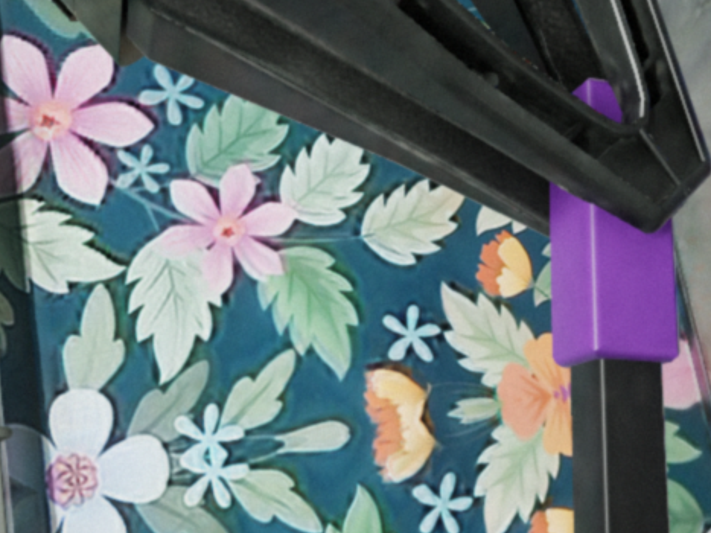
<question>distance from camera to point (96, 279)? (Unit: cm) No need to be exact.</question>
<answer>Approximately 54 centimeters.</answer>
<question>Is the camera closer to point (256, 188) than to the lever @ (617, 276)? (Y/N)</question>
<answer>N</answer>
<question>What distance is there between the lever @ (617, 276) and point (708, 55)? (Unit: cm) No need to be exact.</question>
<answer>My estimate is 43 centimeters.</answer>
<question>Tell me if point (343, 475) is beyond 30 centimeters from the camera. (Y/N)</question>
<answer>Y</answer>
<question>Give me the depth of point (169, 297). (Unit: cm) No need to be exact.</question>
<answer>Its depth is about 55 centimeters.</answer>
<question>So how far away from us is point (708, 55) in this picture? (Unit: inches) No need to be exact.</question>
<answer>It's 21 inches away.</answer>
